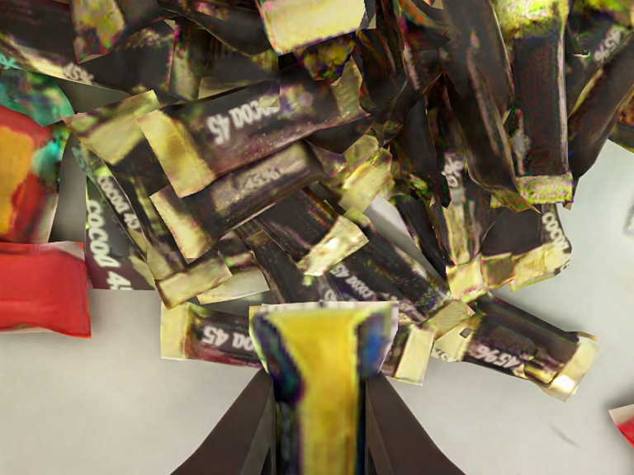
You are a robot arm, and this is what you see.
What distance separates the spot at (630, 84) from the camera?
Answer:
~16.8 cm
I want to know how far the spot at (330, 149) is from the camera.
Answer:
~17.7 cm
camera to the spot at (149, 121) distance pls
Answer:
~16.4 cm
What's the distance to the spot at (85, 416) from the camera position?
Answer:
~21.6 cm
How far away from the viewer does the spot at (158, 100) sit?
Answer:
~16.6 cm
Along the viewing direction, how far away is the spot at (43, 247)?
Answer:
~19.1 cm
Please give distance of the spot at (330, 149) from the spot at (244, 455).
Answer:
~12.1 cm
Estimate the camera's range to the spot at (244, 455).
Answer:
~7.2 cm
